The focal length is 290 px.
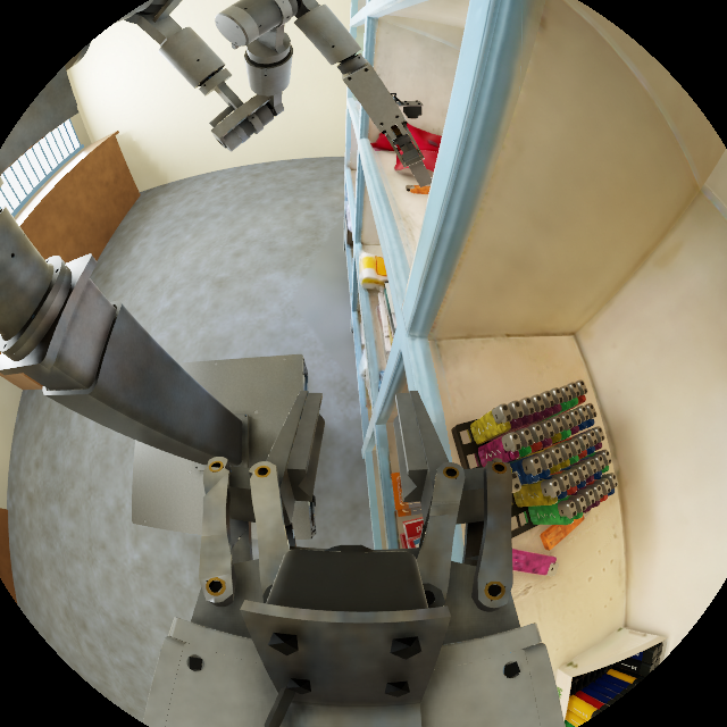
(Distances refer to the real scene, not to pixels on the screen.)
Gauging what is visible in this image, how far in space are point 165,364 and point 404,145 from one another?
1.762ft

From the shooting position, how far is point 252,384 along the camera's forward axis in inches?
34.20

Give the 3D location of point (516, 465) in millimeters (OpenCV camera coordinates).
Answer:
(137, 91, 226)

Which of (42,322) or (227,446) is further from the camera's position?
(227,446)

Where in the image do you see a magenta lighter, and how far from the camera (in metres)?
(526,558), 0.221 metres

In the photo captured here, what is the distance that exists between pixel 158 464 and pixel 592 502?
3.384ft

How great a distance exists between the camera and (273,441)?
794mm

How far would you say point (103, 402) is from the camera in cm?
26.4

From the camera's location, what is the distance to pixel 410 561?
40mm

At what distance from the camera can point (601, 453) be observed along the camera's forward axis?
210mm

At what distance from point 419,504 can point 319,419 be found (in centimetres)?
51.3

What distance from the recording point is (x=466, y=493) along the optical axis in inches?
3.67

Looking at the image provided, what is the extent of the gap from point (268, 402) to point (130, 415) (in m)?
0.535

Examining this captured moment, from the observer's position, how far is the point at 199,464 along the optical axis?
28.78 inches

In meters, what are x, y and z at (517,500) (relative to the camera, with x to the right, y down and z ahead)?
(0.156, 0.139, 0.244)

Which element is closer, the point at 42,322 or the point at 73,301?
the point at 42,322

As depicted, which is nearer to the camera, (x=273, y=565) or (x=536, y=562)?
(x=273, y=565)

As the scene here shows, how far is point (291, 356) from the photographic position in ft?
3.020
